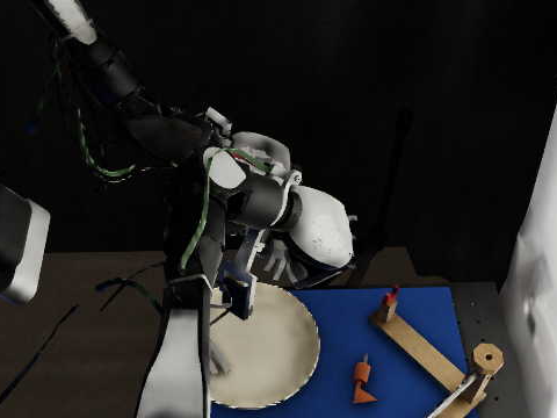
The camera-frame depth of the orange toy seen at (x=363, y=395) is 105 cm.
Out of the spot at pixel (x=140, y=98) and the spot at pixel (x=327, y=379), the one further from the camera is the spot at pixel (x=327, y=379).
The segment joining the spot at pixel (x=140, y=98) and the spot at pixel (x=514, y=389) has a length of 64 cm.
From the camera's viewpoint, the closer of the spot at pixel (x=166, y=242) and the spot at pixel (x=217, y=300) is the spot at pixel (x=166, y=242).
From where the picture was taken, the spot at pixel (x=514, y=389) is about 107 cm away.
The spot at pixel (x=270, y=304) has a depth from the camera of 114 cm.
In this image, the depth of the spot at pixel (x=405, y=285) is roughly 117 cm.
